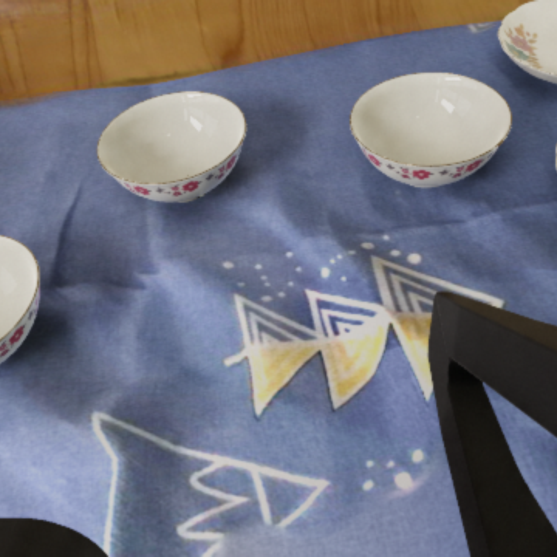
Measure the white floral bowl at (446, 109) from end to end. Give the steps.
True span ~ 8.8 cm
Edge pixels: (351, 129), (509, 129)
Apparent span = 509 - 351 = 158 px
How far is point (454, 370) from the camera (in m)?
0.112
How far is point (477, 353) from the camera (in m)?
0.097
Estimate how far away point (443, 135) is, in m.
0.409
